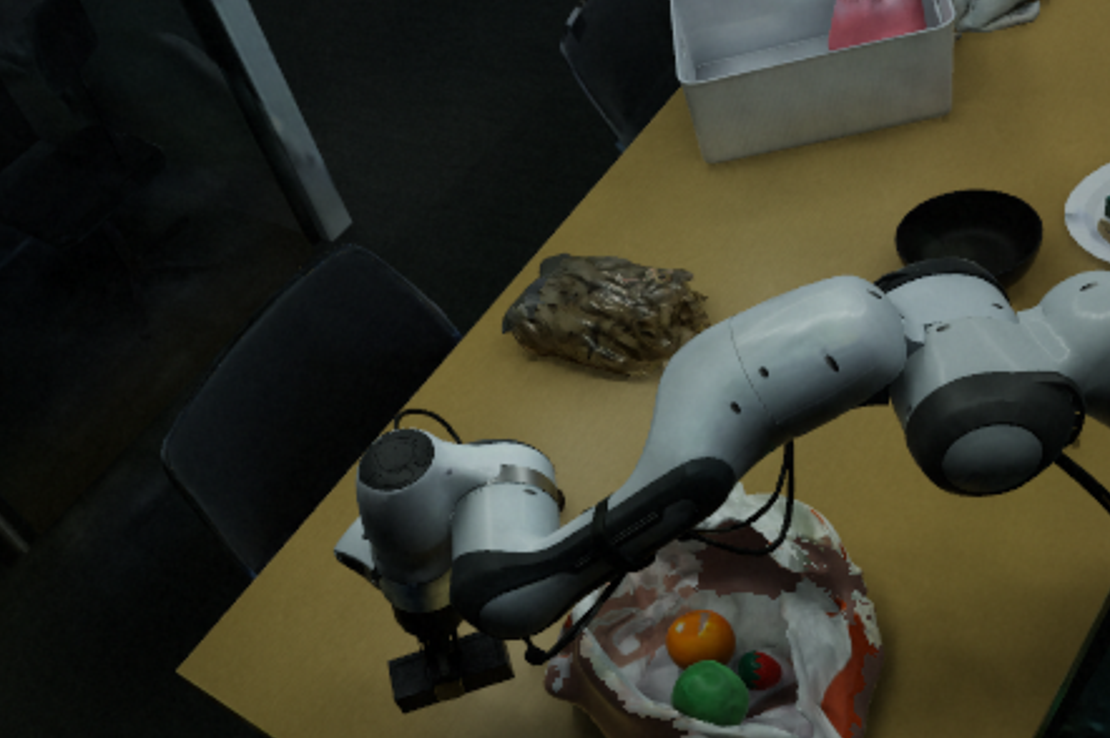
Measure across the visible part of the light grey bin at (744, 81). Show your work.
Actual span ≈ 40.4 cm
Edge pixels: (680, 82), (956, 12)
Span in the image = √((956 - 680)² + (82 - 12)²) = 285 px
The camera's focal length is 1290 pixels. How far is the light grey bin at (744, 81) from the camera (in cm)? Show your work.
Depth = focal length × actual span / span in the image = 1290 × 40.4 / 285 = 182.9 cm
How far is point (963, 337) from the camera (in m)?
0.962
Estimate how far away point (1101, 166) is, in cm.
171.2
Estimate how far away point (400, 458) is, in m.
1.108
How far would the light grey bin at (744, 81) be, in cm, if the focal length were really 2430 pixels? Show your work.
Depth = focal length × actual span / span in the image = 2430 × 40.4 / 285 = 344.5 cm
